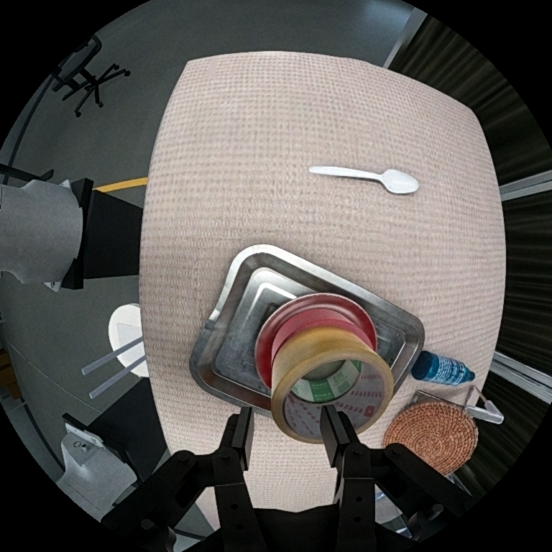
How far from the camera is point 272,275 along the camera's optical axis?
8.65 inches

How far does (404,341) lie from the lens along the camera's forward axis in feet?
0.731

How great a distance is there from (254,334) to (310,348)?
0.101m

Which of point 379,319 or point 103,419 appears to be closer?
point 379,319

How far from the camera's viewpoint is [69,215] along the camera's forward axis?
182 millimetres

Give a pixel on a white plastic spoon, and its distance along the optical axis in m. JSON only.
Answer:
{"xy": [397, 184], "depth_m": 0.213}

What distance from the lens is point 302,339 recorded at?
0.510 feet

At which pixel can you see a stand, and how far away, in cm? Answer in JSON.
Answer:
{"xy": [468, 407], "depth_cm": 15.4}

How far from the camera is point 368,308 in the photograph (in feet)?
0.703

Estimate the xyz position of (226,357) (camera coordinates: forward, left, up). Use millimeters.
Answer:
(225, 58, -94)

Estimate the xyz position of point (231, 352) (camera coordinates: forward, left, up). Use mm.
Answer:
(224, 50, -87)

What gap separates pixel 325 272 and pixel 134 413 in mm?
571

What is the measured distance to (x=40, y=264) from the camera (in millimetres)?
151

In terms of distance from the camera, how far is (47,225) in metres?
0.145

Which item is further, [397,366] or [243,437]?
[397,366]

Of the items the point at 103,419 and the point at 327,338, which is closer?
the point at 327,338

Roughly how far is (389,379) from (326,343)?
5.8 cm

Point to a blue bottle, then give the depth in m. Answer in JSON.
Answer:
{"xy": [430, 370], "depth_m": 0.189}

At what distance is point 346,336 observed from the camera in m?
0.146

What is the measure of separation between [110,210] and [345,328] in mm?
388
